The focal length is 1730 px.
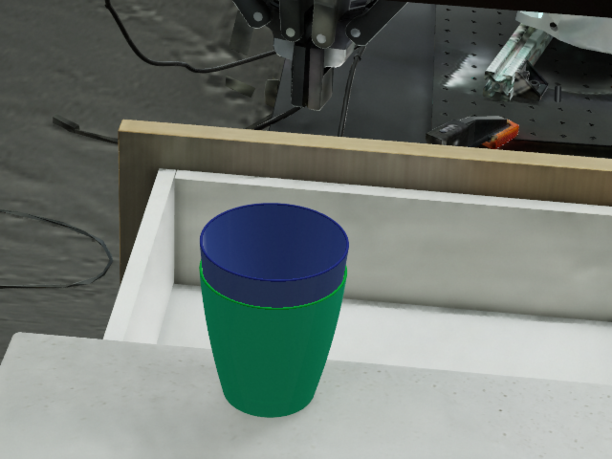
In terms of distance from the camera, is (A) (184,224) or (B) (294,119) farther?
(B) (294,119)

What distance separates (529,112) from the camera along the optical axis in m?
1.526

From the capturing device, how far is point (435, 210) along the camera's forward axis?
4.194 ft

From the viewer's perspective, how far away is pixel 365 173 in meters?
1.282

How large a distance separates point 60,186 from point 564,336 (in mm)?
1702

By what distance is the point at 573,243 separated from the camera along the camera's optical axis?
1282 mm

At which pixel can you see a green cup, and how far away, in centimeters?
(273, 351), 89.3 centimeters

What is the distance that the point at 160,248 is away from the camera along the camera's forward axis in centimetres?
124.2

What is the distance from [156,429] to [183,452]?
2.4 centimetres

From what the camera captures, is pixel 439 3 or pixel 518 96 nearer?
pixel 439 3

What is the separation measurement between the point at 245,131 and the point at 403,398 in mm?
389

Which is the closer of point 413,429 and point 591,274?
point 413,429

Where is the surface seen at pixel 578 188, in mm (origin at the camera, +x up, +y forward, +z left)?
(30, 1273, -200)

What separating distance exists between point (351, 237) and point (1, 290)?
4.601ft

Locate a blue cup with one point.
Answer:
[303, 241]

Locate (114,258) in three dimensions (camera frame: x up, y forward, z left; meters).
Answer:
(-0.045, 2.697, 0.298)

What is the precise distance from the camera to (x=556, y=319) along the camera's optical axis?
131.4 centimetres

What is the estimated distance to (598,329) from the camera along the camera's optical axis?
4.282 ft

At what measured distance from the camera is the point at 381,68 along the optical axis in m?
1.618
